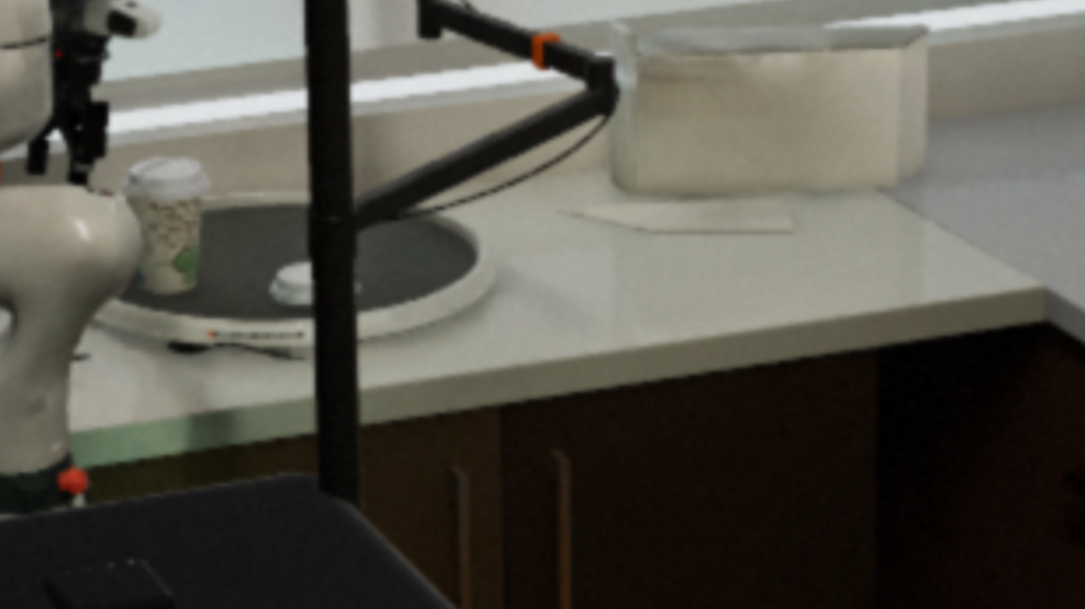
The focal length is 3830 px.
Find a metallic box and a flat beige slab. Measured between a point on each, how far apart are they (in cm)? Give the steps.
Metallic box: pixel (736, 40), depth: about 436.3 cm
Flat beige slab: pixel (778, 222), depth: about 424.6 cm
Difference in the image plane: about 20.8 cm
Depth difference = 436.3 - 424.6 = 11.7 cm
Total distance = sqrt(difference in the image plane^2 + depth difference^2) = sqrt(20.8^2 + 11.7^2) = 23.9 cm
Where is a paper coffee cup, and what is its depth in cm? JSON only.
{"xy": [166, 225], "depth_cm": 398.1}
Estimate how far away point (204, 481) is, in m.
3.760
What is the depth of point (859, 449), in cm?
400.6
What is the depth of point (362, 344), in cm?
390.7
